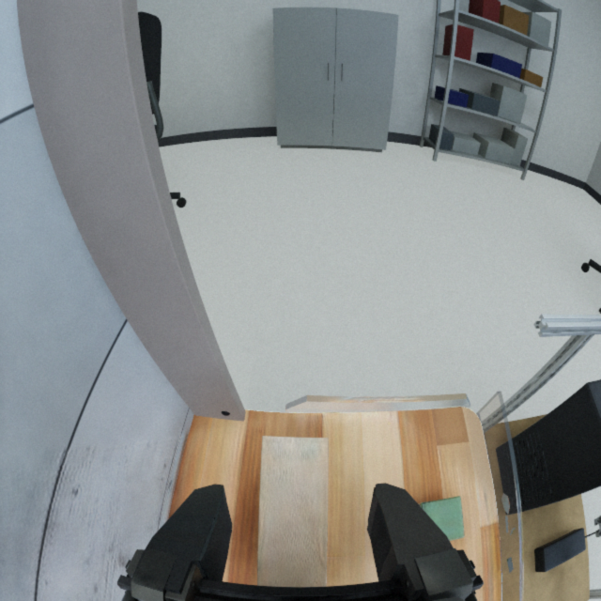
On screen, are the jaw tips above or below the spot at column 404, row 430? Below
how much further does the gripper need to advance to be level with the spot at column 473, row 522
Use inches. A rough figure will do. Approx. 2 inches
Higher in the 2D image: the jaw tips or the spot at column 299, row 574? The jaw tips
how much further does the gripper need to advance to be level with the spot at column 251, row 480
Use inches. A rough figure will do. Approx. 3 inches
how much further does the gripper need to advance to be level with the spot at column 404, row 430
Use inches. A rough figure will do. Approx. 4 inches
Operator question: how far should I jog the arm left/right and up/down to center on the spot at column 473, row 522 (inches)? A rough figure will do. 5 inches to the right / 4 inches down
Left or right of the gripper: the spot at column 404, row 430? Right
